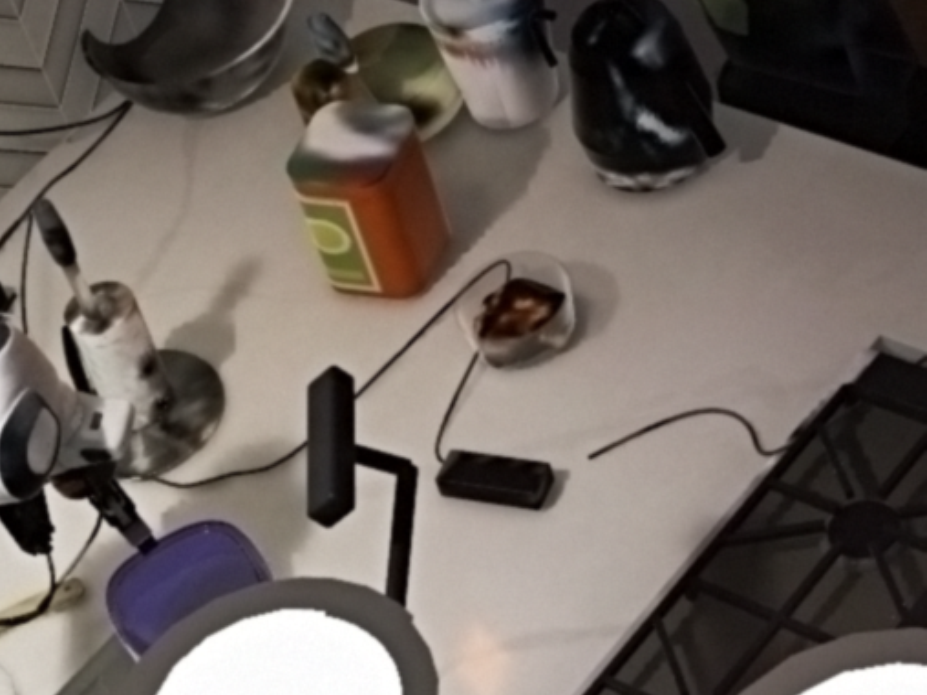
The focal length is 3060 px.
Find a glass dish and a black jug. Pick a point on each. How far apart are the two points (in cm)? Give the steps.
Glass dish: pixel (514, 324), depth ≈ 342.0 cm
Black jug: pixel (639, 145), depth ≈ 346.9 cm
Offset in the image plane ≈ 25.3 cm
Depth offset = 346.9 - 342.0 = 4.9 cm
Distance = sqrt(offset in the image plane^2 + depth offset^2) = sqrt(25.3^2 + 4.9^2) = 25.8 cm
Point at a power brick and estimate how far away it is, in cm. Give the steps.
Pixel: (474, 472)
Edge pixels: (438, 471), (551, 487)
Apparent size = sqrt((551 - 438)^2 + (487 - 471)^2) = 114 px
Actual size ≈ 12.5 cm
Distance = focal length * actual size / apparent size = 3060 * 12.5 / 114 = 335.5 cm
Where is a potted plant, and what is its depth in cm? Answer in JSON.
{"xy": [501, 46], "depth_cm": 356.5}
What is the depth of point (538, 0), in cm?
356.1
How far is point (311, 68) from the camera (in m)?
3.571
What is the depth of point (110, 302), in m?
3.443
